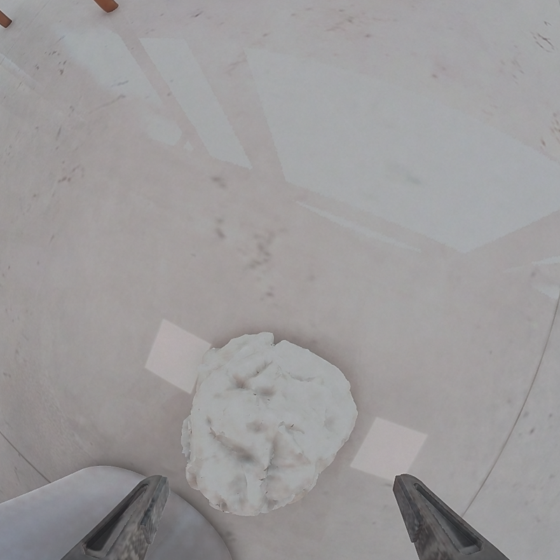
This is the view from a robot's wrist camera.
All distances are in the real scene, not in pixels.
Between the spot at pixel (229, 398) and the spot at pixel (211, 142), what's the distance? 19.4 cm.
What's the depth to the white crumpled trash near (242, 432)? 13.1 cm.
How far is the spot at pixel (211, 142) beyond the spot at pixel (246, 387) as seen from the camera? 8.3 cm.
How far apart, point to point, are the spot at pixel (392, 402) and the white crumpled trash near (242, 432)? 12.1 cm.
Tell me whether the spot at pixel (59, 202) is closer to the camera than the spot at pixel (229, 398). No.
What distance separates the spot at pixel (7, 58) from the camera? 31.6 cm.
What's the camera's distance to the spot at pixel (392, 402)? 20.6 cm.
